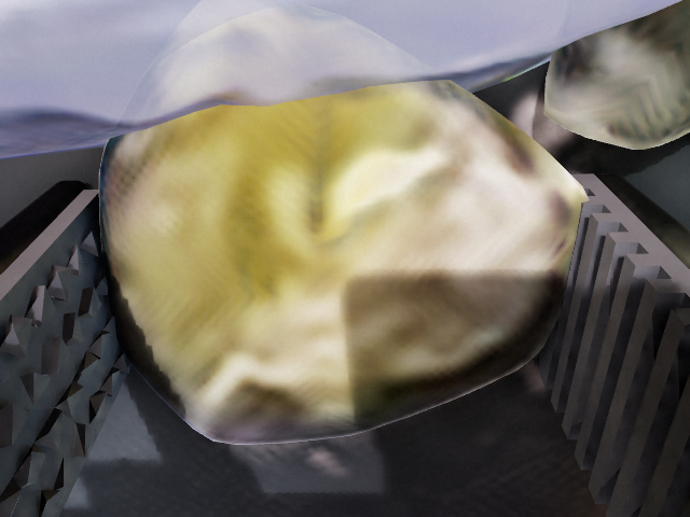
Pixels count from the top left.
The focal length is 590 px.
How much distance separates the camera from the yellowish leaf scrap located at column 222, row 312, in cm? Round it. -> Around 6 centimetres.
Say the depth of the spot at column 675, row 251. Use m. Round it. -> Around 0.05 metres.
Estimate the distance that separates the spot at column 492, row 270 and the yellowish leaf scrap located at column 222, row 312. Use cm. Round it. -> Around 3 centimetres.
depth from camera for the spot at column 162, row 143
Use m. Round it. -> Around 0.05 metres.
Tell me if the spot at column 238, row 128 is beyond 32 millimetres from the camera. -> Yep.
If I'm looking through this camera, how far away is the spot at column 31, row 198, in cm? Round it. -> Around 7 centimetres.
